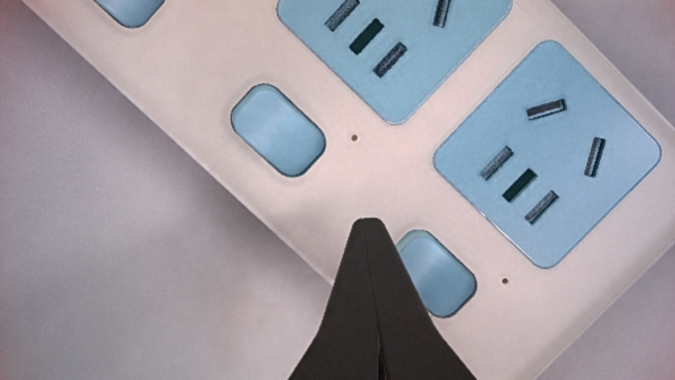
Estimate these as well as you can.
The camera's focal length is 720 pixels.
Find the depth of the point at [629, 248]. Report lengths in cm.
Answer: around 14.3 cm
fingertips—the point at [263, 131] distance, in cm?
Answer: around 2.9 cm
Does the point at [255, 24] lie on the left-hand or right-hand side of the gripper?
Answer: left
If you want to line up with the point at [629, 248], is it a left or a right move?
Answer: right
